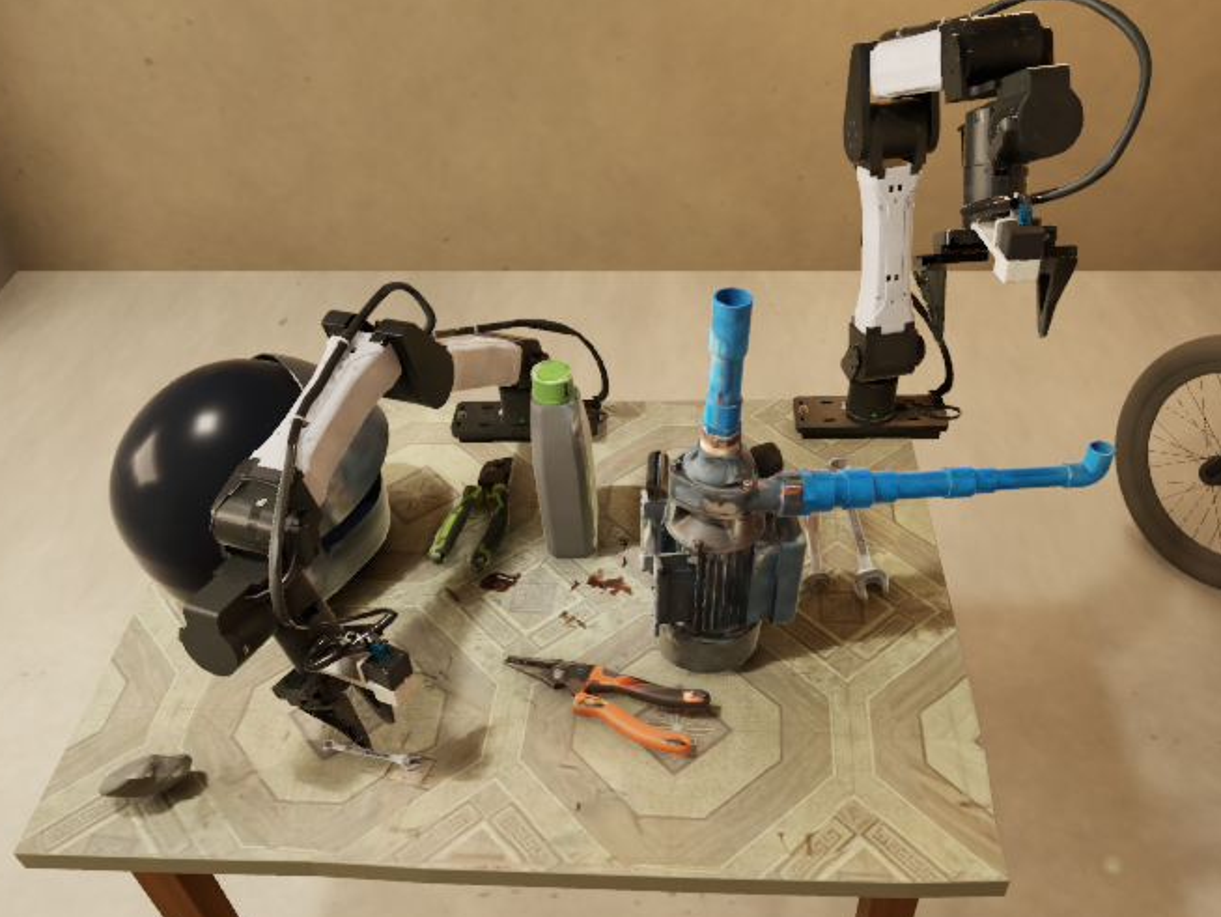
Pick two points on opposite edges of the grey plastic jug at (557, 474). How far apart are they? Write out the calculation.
True span ~ 6.3 cm
Edges: (536, 476), (593, 471)
Apparent span = sqrt((593 - 536)**2 + (476 - 471)**2) = 57 px
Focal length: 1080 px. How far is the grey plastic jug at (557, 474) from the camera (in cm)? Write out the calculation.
Depth = focal length * true span / apparent span = 1080 * 6.3 / 57 = 119.4 cm
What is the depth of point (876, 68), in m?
1.149
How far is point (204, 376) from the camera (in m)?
1.110
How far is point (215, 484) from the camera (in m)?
1.083
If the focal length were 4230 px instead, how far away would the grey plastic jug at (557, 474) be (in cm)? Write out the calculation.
Depth = focal length * true span / apparent span = 4230 * 6.3 / 57 = 467.5 cm
